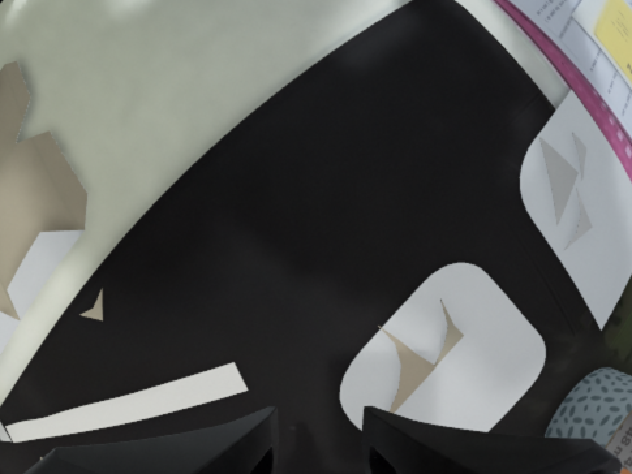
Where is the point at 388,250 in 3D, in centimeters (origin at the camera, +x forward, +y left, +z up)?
(12.8, -2.9, -0.6)

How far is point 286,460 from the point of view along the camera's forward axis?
0.413 feet

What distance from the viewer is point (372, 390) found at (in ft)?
0.413

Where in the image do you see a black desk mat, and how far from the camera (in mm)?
(233,261), 128 mm

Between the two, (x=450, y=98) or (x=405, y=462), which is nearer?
(x=405, y=462)

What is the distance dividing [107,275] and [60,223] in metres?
0.042

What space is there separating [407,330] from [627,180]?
16.9cm

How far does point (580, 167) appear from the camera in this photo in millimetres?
127

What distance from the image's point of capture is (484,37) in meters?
0.132

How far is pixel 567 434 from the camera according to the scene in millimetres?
111

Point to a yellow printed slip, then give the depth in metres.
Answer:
(617, 41), 0.131 metres

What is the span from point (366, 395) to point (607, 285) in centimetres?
14.8

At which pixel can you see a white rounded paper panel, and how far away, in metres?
(593, 262), 0.129 metres

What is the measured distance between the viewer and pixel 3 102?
0.418 feet

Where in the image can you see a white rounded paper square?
(473,401)

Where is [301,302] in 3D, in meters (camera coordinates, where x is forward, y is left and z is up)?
(0.128, 0.006, -0.026)

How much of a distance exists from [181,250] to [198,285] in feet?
0.054

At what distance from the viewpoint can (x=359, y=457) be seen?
0.126 metres

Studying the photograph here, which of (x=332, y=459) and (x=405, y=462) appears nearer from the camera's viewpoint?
(x=405, y=462)

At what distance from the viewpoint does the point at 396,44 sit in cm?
13.1
